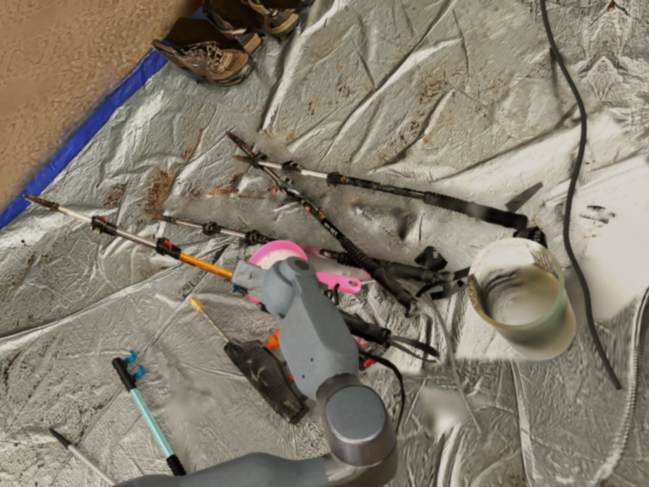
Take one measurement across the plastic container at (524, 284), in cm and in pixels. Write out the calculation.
Actual size ~ 16.4 cm
Opposite edges: (495, 327), (559, 263)
Size in pixels = sqrt((559 - 495)**2 + (327 - 263)**2) = 91 px
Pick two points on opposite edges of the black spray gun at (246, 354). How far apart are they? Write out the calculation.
Actual size ~ 7.7 cm
Opposite edges: (235, 365), (262, 342)
Size in pixels = sqrt((262 - 235)**2 + (365 - 342)**2) = 35 px
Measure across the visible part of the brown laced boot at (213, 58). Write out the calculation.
Actual size ~ 22.1 cm
Opposite edges: (172, 27), (243, 82)
Size in pixels = sqrt((243 - 172)**2 + (82 - 27)**2) = 90 px
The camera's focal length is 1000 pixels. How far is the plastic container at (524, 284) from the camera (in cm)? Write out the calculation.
Distance = focal length * actual size / size in pixels = 1000 * 16.4 / 91 = 180.2 cm
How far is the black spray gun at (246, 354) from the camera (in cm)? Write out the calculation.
Distance = focal length * actual size / size in pixels = 1000 * 7.7 / 35 = 220.0 cm
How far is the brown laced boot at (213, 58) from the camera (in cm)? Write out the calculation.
Distance = focal length * actual size / size in pixels = 1000 * 22.1 / 90 = 245.6 cm
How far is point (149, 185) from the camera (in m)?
2.463
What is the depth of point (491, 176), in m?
2.153
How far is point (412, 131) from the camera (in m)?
2.262
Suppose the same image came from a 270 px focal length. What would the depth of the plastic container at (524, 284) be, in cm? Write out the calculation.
Distance = focal length * actual size / size in pixels = 270 * 16.4 / 91 = 48.7 cm
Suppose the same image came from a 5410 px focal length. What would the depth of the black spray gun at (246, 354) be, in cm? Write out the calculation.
Distance = focal length * actual size / size in pixels = 5410 * 7.7 / 35 = 1190.2 cm
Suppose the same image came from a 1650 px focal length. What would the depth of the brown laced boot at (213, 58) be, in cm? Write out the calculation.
Distance = focal length * actual size / size in pixels = 1650 * 22.1 / 90 = 405.2 cm
